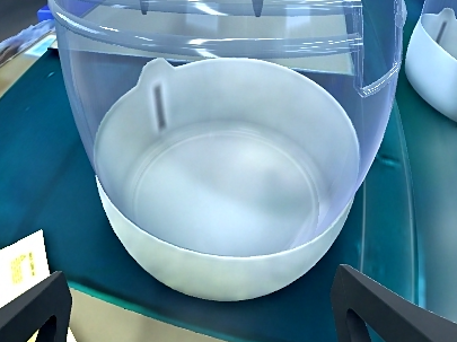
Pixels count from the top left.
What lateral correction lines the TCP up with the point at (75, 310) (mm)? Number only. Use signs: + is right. -80
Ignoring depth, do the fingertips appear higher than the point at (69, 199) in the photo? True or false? False.
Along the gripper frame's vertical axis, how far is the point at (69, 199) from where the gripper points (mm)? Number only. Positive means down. 55
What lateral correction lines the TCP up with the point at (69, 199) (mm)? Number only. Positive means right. -102
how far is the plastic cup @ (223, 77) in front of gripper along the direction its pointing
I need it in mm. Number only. 11
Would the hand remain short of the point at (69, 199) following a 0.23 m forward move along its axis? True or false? False.
